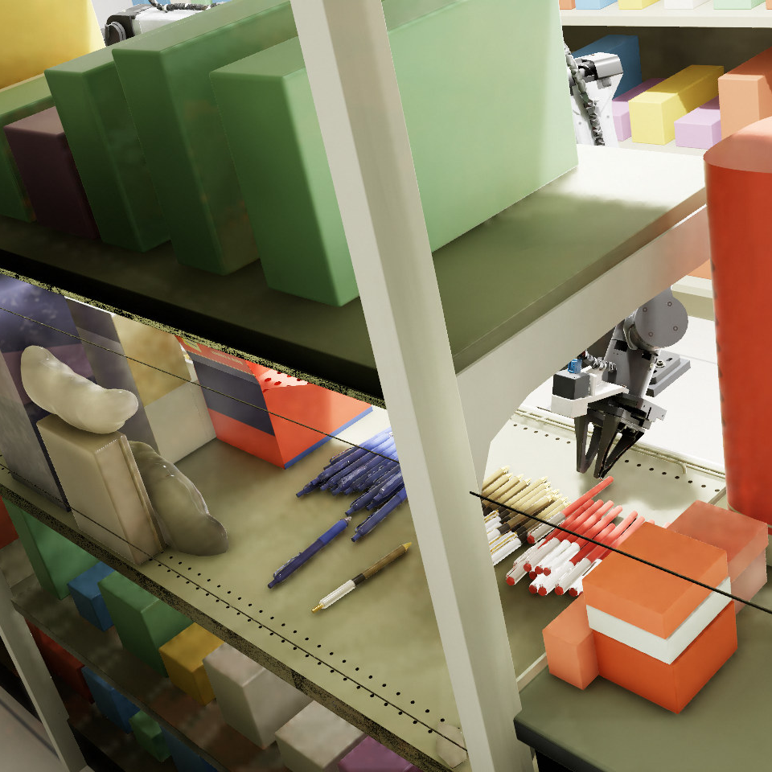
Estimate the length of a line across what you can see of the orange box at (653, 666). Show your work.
Physical size ≈ 10.5 cm
Edge pixels: (605, 677), (735, 650)
Size in pixels = √((735 − 605)² + (677 − 650)²) = 133 px
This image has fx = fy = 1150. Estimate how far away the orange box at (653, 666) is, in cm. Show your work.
Distance = focal length × physical size / size in pixels = 1150 × 10.5 / 133 = 90.8 cm
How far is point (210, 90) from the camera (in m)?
0.950
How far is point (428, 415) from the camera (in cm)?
74.8
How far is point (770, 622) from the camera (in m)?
0.931
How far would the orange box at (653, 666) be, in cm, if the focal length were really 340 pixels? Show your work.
Distance = focal length × physical size / size in pixels = 340 × 10.5 / 133 = 26.8 cm
